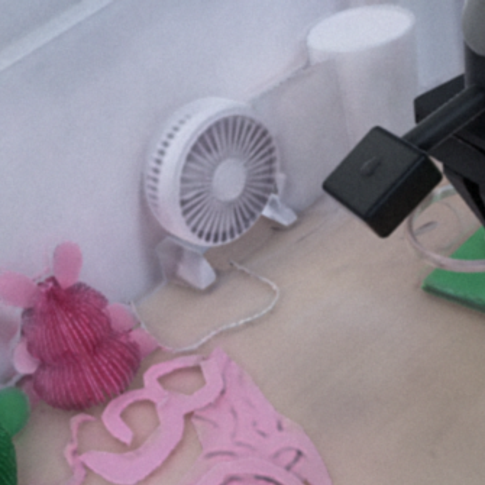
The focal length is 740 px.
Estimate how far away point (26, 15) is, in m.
0.504
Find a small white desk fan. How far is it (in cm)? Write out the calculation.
Location: (220, 178)
Edge pixels: (191, 101), (231, 241)
Size in pixels = sqrt((231 - 191)**2 + (241 - 101)**2) = 146 px
Real size ~ 11.4 cm
Depth = focal length * real size / size in pixels = 740 * 11.4 / 146 = 57.8 cm
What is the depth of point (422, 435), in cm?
43.8
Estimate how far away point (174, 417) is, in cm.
49.9
